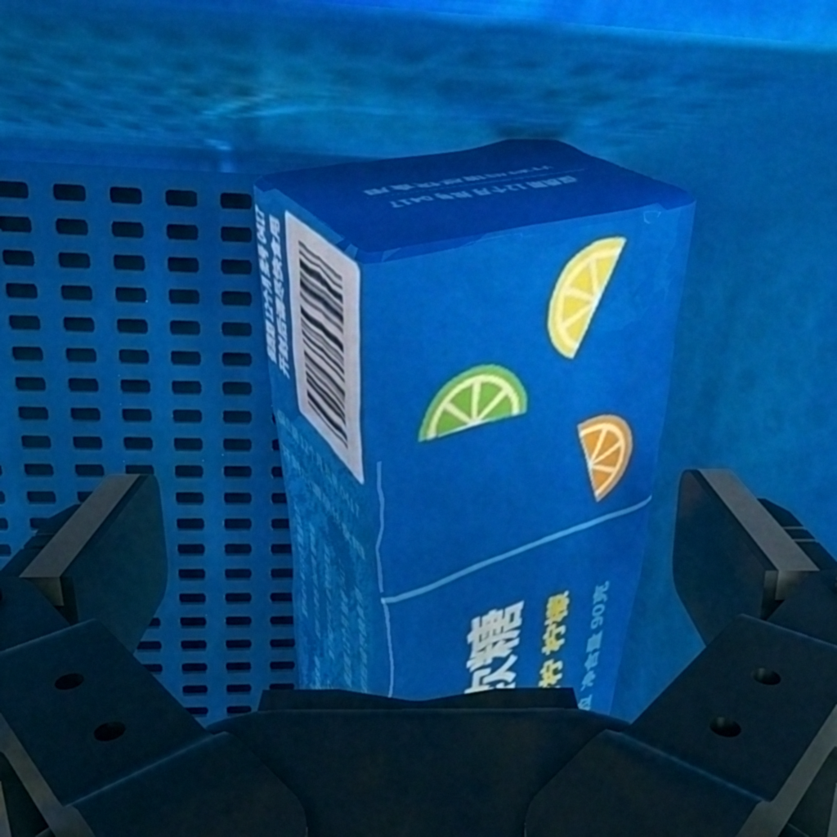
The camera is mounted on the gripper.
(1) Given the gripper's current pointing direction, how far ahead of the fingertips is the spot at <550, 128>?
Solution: approx. 27 millimeters
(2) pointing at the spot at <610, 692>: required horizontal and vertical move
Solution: 43 millimeters to the right, 58 millimeters down
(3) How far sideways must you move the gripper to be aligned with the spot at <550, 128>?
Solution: 23 millimeters to the right
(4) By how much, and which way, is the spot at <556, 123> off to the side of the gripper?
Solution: 24 millimeters to the right
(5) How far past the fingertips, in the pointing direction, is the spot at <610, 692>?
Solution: approx. 30 millimeters
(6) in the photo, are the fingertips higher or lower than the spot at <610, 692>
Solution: higher
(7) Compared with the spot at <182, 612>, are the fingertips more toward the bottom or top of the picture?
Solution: top
